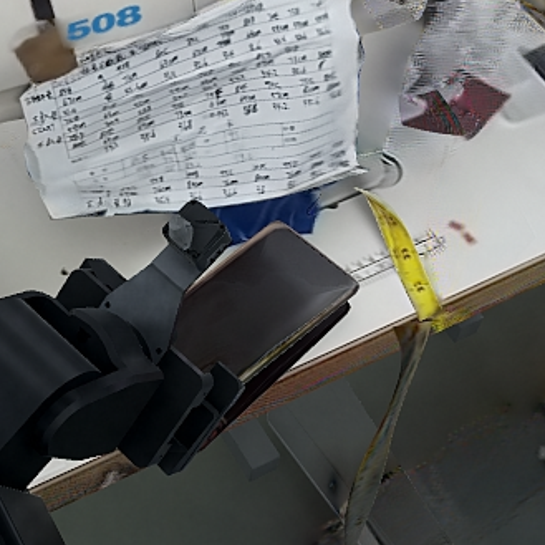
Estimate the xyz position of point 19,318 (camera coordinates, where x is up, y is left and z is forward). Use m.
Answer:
(-0.022, 0.121, 0.563)

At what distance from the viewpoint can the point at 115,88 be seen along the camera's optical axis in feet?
2.294

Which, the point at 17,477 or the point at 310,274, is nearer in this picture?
the point at 17,477

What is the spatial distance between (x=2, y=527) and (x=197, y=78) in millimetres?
315

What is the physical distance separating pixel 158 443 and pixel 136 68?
0.222m

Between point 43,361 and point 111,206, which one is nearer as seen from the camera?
point 43,361

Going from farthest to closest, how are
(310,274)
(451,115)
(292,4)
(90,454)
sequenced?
(451,115)
(310,274)
(292,4)
(90,454)

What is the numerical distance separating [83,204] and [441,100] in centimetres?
27.9

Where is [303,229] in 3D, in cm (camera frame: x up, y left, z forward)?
(3.1, -2.3, 86.9)

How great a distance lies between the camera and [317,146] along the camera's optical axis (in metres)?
0.780

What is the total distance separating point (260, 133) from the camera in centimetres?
76.6

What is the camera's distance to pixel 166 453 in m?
0.651

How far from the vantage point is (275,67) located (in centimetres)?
73.9

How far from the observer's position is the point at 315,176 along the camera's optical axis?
0.796 meters

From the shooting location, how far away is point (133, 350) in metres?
0.606

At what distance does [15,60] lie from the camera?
2.151 feet

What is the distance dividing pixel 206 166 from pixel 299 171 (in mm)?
62

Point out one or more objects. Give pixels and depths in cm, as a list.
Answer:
- paper sheet (227, 73): 73.1 cm
